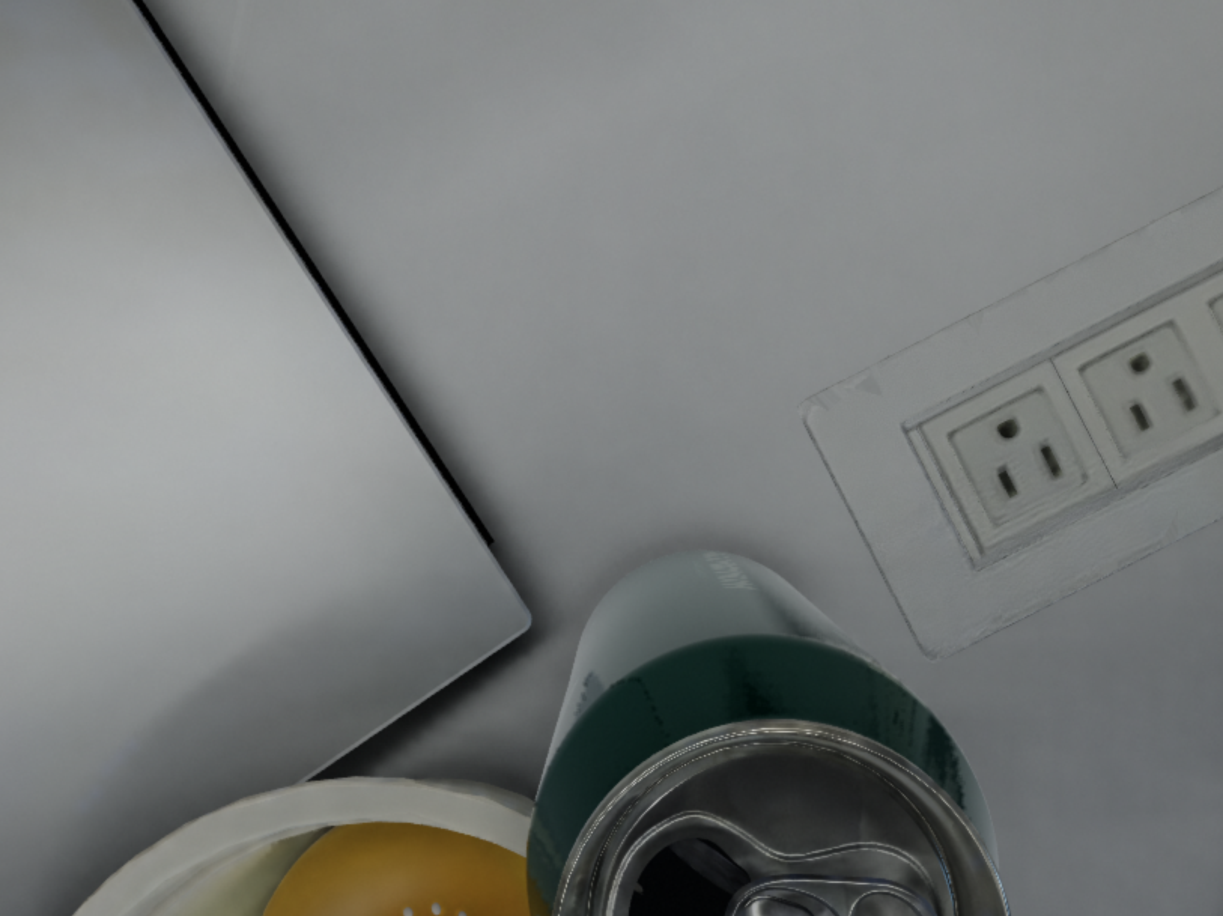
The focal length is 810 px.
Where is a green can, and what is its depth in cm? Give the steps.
Position in the image: (761, 867)
Edge pixels: (529, 912), (991, 820)
Size in pixels = sqrt((991 - 529)^2 + (912 - 820)^2) = 471 px
Actual size ≈ 6.0 cm
Distance = focal length * actual size / size in pixels = 810 * 6.0 / 471 = 10.3 cm
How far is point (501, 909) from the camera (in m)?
0.19
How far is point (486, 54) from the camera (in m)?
0.22
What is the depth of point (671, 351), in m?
0.22
